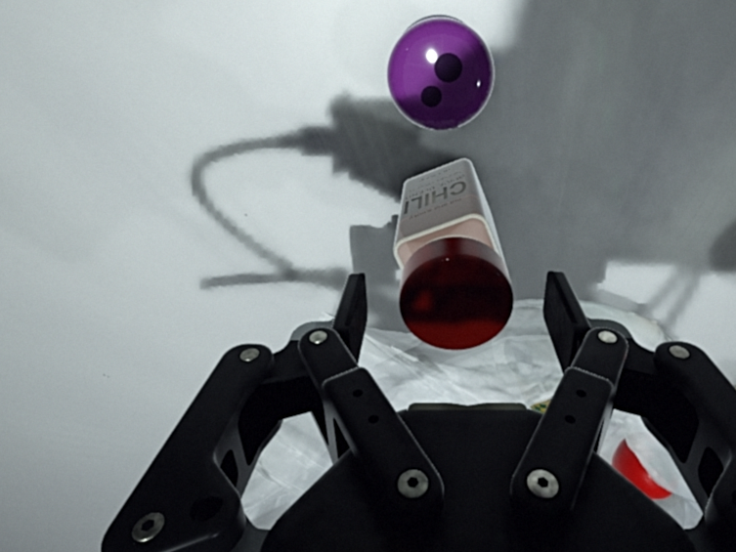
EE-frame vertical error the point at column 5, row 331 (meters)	down by 0.10
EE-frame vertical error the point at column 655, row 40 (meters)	up by 0.09
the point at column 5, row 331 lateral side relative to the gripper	left
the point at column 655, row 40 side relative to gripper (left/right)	right
